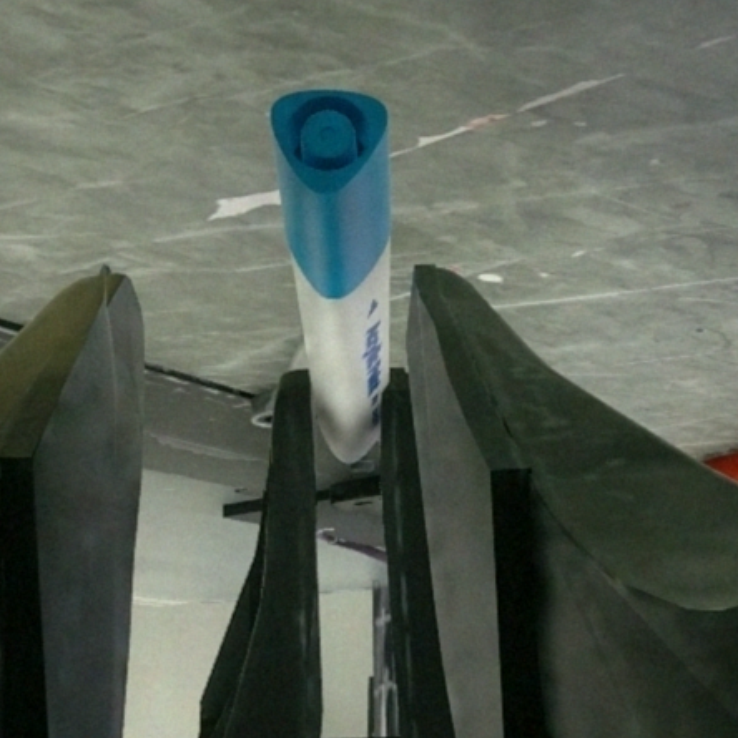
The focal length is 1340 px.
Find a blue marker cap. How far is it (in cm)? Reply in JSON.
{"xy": [339, 210], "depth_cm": 13.9}
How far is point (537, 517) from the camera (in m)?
0.086
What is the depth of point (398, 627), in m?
0.210
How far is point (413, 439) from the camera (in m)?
0.219
